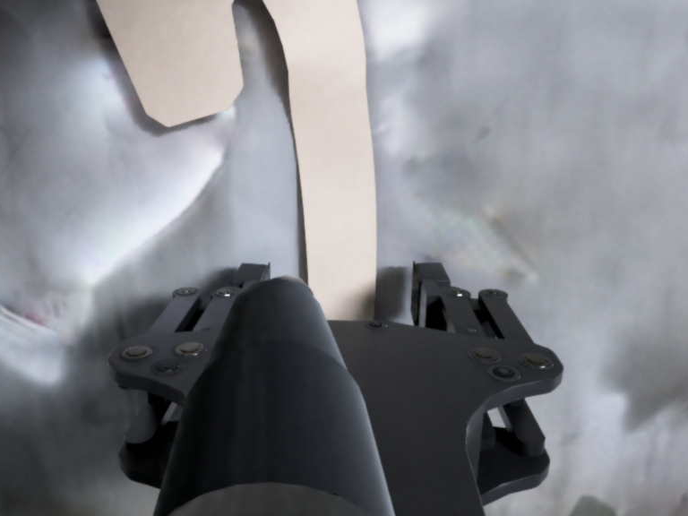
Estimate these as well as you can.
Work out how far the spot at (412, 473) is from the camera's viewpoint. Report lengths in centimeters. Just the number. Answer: 8.9
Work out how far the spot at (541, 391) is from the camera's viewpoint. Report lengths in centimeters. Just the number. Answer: 11.6
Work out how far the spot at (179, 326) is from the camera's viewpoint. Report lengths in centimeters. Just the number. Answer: 14.6
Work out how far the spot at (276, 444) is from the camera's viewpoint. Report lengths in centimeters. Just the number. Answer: 2.0
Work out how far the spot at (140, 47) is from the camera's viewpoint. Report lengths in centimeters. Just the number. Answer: 17.4
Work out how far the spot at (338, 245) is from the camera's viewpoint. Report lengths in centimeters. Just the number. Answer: 19.5
